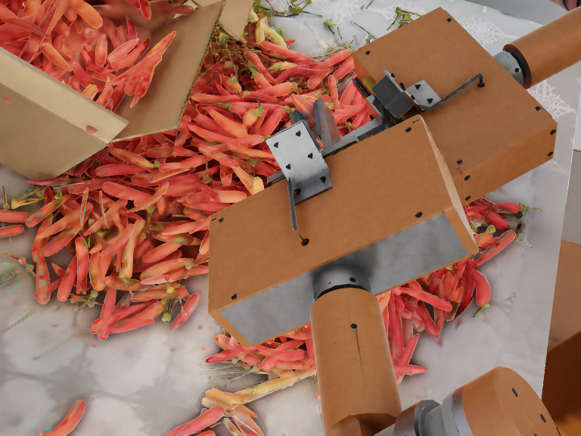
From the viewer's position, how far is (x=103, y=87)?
68.3 cm

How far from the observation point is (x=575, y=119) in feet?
2.704

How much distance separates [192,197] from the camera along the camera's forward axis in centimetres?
70.6

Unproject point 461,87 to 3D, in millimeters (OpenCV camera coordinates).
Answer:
(130, -99, 545)

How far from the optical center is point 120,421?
26.59 inches

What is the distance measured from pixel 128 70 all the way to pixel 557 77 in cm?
50.6

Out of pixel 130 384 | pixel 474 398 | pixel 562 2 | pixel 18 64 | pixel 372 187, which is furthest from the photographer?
pixel 130 384

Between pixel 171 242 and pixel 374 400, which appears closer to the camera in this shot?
pixel 374 400

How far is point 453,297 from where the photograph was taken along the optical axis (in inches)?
28.39

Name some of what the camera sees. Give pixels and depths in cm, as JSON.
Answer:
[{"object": "blotchy chili", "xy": [40, 281], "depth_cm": 71.3}, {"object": "red chili", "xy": [219, 357], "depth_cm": 69.4}]

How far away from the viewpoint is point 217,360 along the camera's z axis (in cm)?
69.5

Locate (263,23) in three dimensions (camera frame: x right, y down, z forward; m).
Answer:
(-0.032, -0.228, 0.845)

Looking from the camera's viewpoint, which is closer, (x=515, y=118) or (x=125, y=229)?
(x=515, y=118)

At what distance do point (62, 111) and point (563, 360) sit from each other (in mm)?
843

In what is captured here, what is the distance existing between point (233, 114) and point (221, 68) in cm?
7.6

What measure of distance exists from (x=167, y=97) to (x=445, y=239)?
0.307 metres

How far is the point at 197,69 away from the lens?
1.990 ft

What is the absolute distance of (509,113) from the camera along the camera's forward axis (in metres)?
0.534
